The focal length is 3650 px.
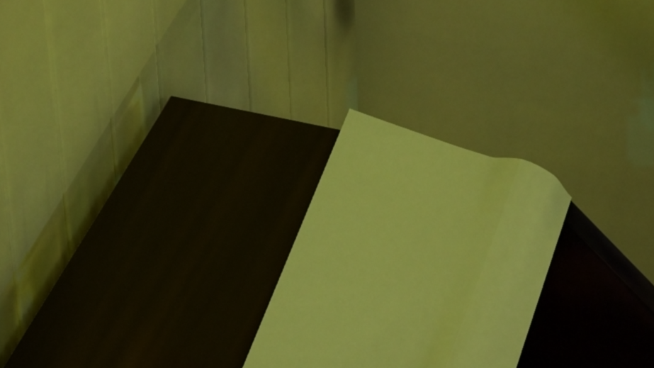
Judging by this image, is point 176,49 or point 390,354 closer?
point 390,354

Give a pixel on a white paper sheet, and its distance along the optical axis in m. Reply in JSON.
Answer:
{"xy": [414, 333], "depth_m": 2.331}

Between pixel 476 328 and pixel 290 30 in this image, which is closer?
pixel 476 328

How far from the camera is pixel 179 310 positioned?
2.358 meters

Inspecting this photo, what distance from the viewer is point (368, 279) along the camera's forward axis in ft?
7.784

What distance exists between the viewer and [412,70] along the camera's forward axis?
302.8 cm

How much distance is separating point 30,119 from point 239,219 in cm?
16.9

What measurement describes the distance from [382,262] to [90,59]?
239 mm

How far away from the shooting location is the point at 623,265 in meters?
2.471

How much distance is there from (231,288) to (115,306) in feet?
0.251

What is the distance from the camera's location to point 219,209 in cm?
243.4

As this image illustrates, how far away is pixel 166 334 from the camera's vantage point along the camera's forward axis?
7.678ft

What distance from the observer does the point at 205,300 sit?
2364mm

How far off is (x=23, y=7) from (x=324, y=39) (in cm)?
67.5

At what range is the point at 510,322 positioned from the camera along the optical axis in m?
2.342

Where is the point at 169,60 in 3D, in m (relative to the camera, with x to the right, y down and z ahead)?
(-0.111, -0.087, 2.582)

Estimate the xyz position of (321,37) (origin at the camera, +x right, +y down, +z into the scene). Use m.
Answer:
(-0.005, -0.118, 2.930)

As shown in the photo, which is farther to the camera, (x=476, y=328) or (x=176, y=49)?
(x=176, y=49)
